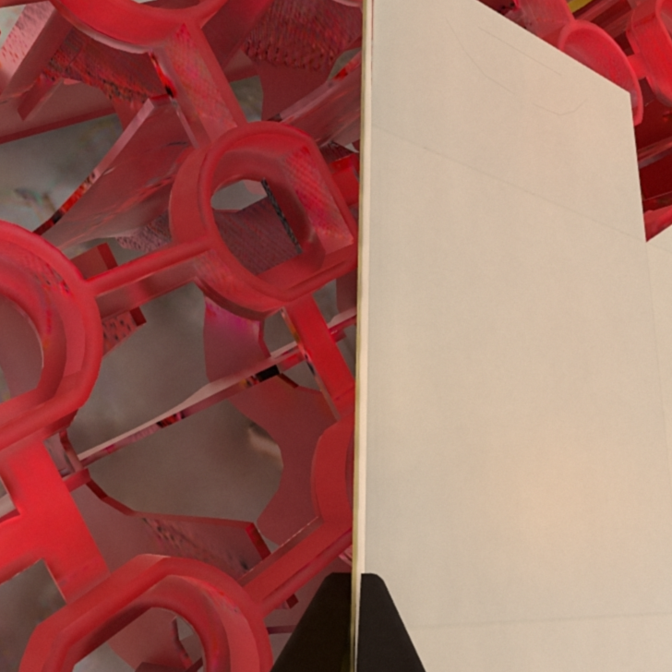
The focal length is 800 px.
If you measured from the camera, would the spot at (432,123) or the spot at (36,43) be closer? The spot at (432,123).
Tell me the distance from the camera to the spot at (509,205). About 199 mm.
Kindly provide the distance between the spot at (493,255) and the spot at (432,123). About 35 mm.
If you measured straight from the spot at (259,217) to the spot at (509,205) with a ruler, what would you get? About 79 mm.
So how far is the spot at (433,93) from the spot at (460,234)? About 36 mm.
